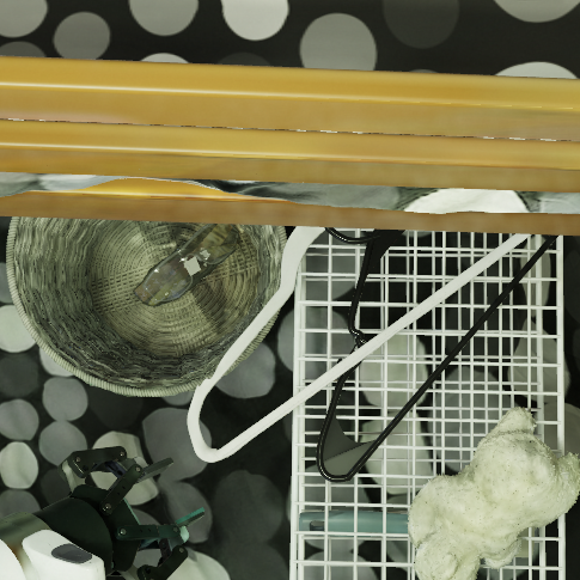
How far into the scene is the cream plush animal @ <520, 470>, counting from the camera (metres)? 1.65m.
Where along the depth axis is the black clothes hanger @ <331, 464>, counting from the camera (metres)? 1.72m.
Distance of the white clothes hanger @ <300, 234> relative to point <185, 334> (metres)? 0.38m.
